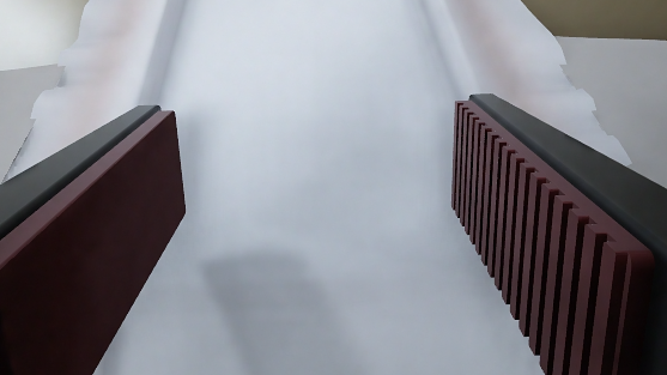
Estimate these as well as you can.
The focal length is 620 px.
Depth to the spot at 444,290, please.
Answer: roughly 12.9 centimeters
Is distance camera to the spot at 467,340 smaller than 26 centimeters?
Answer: yep
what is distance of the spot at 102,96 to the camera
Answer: roughly 15.2 centimeters
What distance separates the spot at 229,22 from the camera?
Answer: roughly 16.1 centimeters
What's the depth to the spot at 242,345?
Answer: roughly 12.5 centimeters
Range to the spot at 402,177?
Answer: roughly 13.9 centimeters
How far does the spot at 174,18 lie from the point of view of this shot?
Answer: roughly 16.0 centimeters
